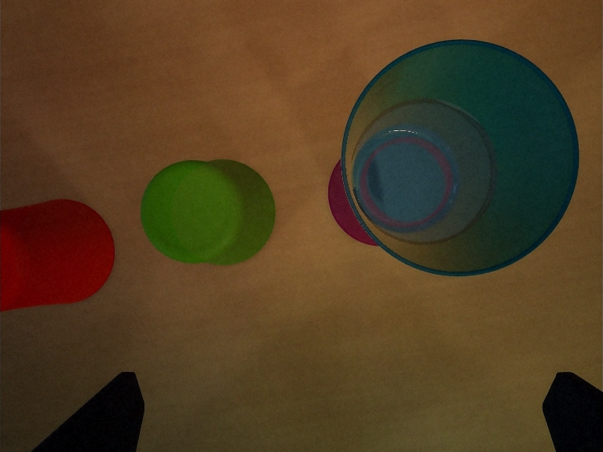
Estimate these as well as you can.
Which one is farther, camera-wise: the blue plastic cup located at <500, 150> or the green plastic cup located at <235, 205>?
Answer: green plastic cup
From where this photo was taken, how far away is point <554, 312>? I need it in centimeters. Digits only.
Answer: 30.3
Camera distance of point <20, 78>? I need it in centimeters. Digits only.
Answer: 30.6
